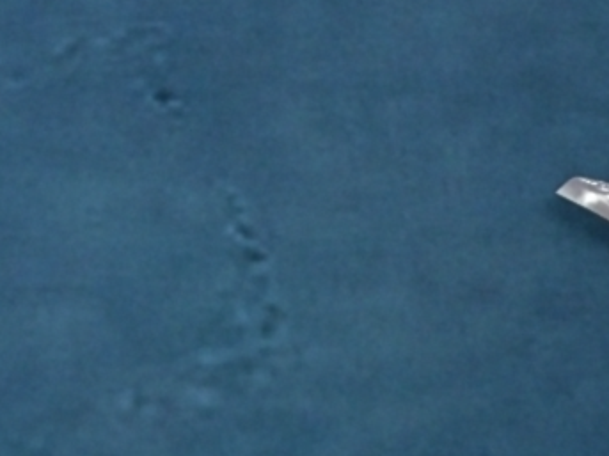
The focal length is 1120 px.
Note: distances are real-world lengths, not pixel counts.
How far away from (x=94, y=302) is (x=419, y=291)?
0.080 meters

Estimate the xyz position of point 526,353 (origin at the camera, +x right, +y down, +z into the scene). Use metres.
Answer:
(0.054, 0.031, 0.271)

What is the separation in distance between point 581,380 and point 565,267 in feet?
0.102

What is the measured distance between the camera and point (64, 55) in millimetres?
312

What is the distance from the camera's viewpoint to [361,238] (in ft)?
0.938

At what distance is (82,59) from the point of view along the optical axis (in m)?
0.311

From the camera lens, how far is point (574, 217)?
292mm

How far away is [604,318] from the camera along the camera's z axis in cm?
27.7

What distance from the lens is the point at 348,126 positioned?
0.996 ft

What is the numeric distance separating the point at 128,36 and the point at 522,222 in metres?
0.121

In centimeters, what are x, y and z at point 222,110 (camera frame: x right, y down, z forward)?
(-2.2, -3.2, 30.4)

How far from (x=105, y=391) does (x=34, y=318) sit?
2.6 centimetres

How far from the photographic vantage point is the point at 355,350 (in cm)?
27.0

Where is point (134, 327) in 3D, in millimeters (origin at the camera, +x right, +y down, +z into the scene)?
(-41, 24, 270)

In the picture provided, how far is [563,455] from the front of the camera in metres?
0.259

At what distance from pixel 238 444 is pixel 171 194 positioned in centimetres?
7.0

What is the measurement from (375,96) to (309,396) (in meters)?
0.091

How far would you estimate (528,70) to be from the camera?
1.038 ft
